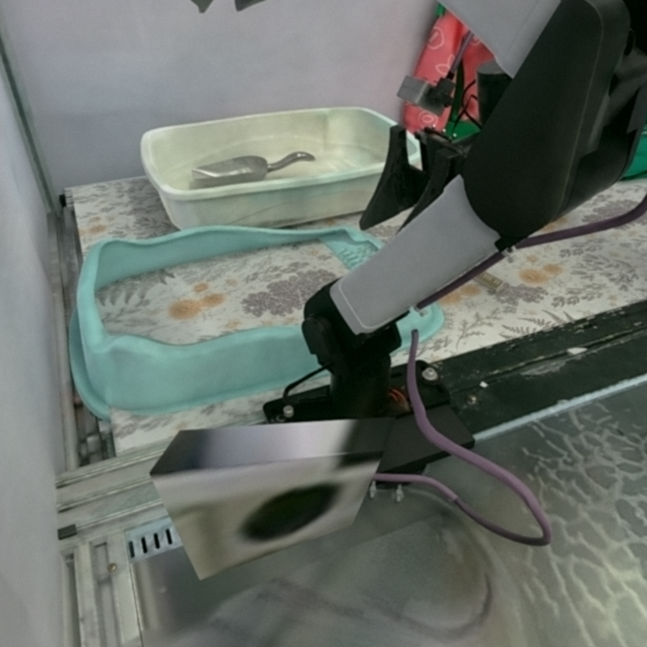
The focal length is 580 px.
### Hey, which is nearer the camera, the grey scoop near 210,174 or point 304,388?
point 304,388

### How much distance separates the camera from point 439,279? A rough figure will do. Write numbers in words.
forty-three centimetres

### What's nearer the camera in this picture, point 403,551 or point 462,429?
point 403,551

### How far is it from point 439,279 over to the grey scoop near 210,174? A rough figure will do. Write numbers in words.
seventy-nine centimetres

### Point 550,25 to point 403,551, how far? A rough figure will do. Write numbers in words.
forty-one centimetres

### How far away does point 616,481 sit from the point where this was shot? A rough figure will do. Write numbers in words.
fifty-six centimetres

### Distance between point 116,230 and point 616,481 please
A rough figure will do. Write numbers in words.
eighty-two centimetres

